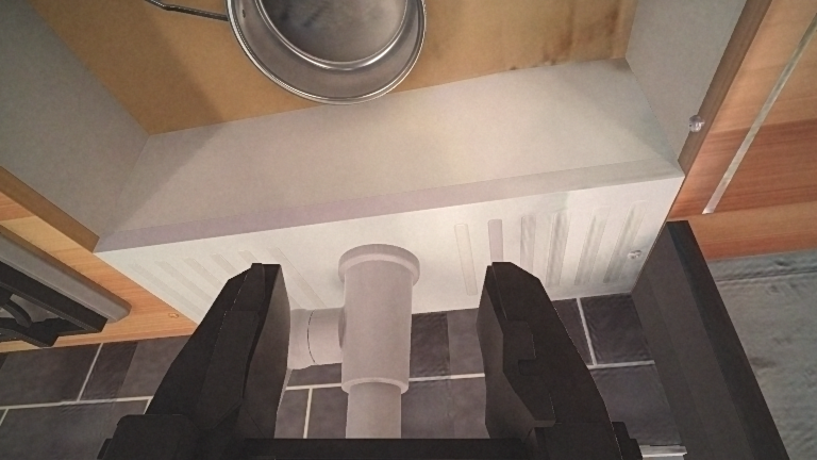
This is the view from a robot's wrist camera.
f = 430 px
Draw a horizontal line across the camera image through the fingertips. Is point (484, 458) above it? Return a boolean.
false
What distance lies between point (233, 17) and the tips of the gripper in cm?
roughly 17.4 centimeters
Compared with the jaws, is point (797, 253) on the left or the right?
right
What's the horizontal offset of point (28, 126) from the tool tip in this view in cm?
left 19.0 centimeters
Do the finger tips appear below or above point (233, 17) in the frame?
below
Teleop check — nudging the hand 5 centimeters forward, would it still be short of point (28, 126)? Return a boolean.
true
